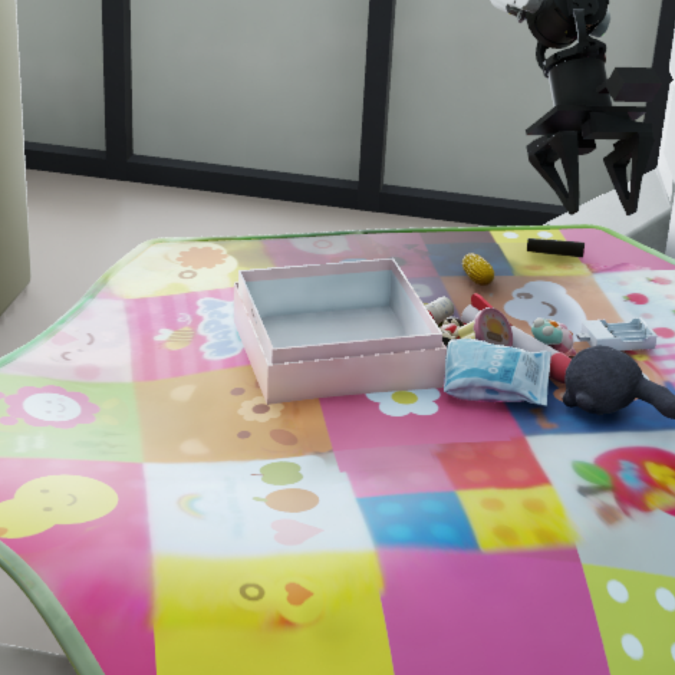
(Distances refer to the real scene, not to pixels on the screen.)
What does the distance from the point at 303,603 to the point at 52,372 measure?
1.678 ft

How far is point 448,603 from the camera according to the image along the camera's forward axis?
1.264 meters

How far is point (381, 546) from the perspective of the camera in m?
1.305

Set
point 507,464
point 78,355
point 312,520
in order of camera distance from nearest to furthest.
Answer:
point 312,520
point 507,464
point 78,355

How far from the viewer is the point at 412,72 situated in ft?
10.235

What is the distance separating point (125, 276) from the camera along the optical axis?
1.823 metres

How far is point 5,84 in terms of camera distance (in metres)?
2.559

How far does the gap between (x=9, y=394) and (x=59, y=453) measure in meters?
0.142

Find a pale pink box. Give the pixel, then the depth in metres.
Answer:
(381, 368), 1.564 metres

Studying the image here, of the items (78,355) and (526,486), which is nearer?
(526,486)

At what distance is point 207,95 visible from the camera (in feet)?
10.630

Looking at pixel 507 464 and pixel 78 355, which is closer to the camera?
pixel 507 464

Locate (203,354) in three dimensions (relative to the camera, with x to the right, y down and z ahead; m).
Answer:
(-0.156, 0.019, 1.657)

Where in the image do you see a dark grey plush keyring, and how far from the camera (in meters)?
(593, 379), 1.524 meters

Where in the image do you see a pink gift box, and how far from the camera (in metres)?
(345, 303), 1.737 metres

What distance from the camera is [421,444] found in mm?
1488

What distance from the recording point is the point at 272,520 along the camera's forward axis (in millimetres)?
1341

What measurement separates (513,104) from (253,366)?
5.457ft

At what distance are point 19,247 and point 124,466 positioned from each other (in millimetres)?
1411

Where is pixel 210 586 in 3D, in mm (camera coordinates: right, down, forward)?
(-109, 212, 1225)
